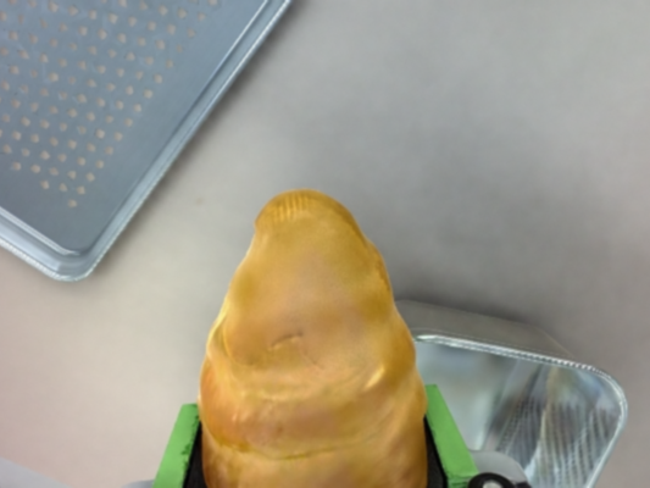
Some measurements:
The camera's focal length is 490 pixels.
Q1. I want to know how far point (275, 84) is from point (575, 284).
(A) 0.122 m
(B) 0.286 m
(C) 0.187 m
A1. C

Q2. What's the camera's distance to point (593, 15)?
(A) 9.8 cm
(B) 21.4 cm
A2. B

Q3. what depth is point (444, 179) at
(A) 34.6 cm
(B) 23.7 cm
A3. B

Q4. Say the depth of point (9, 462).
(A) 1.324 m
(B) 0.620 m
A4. A

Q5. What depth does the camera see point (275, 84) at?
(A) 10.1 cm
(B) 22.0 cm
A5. B

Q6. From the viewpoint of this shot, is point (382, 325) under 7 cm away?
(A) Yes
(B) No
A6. B

